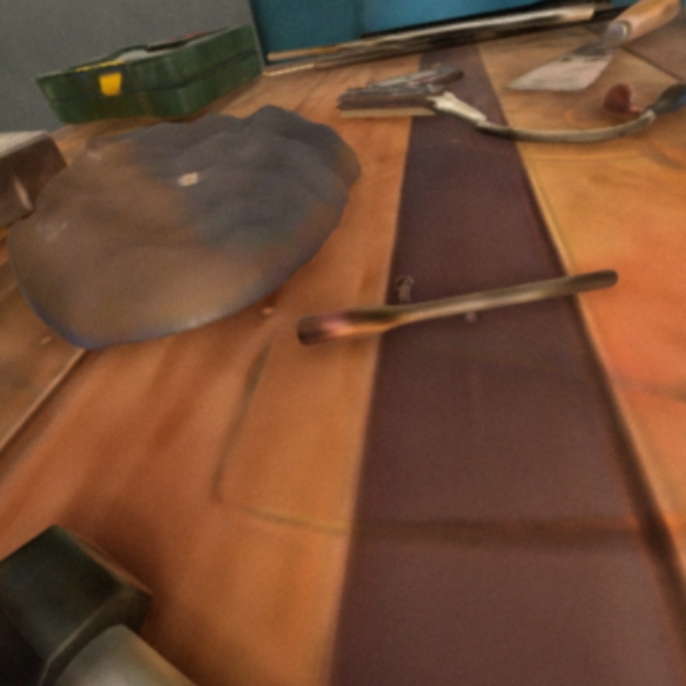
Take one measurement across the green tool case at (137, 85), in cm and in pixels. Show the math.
Physical span ≈ 20.9 cm
Edge pixels: (48, 103), (259, 61)
Apparent span = √((259 − 48)² + (103 − 61)²) = 215 px
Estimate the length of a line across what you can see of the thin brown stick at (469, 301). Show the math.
Physical span ≈ 8.5 cm
Edge pixels: (297, 333), (617, 275)
Apparent span = √((617 − 297)² + (333 − 275)²) = 325 px
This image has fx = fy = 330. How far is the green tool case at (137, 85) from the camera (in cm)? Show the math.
Depth = focal length × physical span / apparent span = 330 × 20.9 / 215 = 32.1 cm
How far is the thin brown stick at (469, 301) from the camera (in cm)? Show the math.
Depth = focal length × physical span / apparent span = 330 × 8.5 / 325 = 8.6 cm
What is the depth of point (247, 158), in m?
0.13
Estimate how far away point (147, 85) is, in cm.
27.0
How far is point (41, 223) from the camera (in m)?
0.11
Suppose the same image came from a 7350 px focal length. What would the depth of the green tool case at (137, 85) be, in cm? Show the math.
Depth = focal length × physical span / apparent span = 7350 × 20.9 / 215 = 714.5 cm
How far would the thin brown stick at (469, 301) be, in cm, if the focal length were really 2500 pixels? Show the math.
Depth = focal length × physical span / apparent span = 2500 × 8.5 / 325 = 65.4 cm
